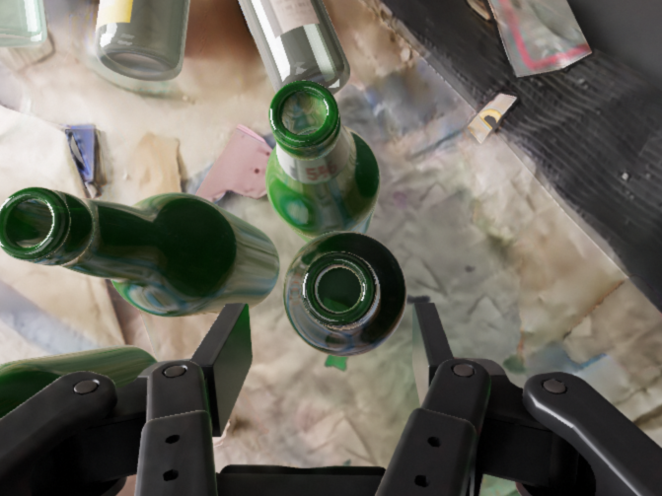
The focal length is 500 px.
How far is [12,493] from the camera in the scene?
3.71 inches

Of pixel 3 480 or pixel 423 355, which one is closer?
pixel 3 480

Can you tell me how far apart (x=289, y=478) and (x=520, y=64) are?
437mm

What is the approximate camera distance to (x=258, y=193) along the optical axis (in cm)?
43.7

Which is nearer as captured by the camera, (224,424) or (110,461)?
(110,461)

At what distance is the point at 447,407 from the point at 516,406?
20 mm

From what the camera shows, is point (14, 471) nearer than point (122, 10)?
Yes

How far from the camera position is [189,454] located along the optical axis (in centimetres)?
8.6

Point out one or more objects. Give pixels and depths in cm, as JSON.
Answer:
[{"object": "green glass bottle", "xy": [304, 170], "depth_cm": 21.3}]

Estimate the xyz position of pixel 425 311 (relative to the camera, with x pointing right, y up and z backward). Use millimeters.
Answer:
(28, -18, -149)

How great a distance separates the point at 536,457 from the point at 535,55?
16.34 inches

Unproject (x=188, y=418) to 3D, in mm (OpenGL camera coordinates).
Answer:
(-26, -31, -94)

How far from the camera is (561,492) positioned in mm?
109

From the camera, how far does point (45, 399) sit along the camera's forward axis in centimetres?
10.8

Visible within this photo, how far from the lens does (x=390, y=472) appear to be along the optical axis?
8.1 cm

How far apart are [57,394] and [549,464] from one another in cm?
10.4

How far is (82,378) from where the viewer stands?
0.115 meters

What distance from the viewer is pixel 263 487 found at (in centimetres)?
8.7
